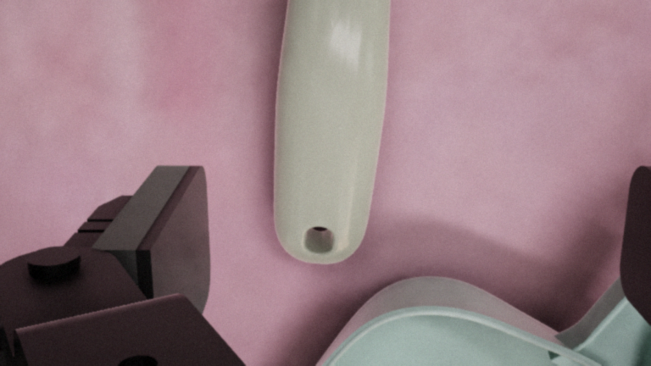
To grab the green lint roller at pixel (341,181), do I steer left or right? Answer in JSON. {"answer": "left"}
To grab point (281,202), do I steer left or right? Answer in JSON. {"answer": "left"}
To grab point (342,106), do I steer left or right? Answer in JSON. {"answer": "left"}
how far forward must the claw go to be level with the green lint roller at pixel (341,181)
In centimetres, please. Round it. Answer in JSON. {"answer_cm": 9}
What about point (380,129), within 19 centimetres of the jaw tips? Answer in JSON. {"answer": true}
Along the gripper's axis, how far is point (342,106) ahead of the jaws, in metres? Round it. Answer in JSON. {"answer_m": 0.08}
